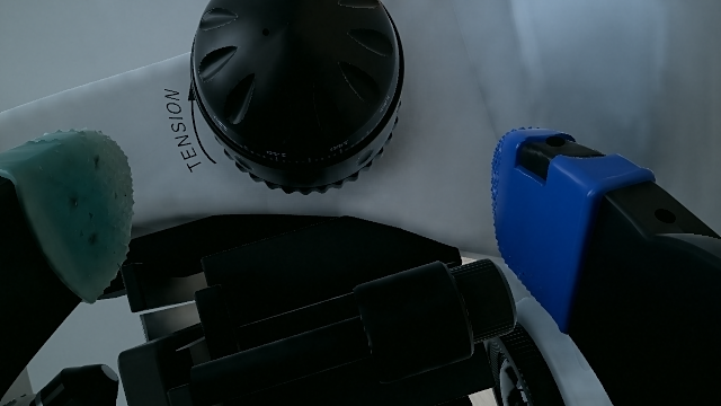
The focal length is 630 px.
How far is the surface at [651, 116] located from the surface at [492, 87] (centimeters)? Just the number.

5.2

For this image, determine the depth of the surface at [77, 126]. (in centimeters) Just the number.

19.5

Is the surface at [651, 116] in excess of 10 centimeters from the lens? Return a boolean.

True

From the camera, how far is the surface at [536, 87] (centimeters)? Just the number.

19.7

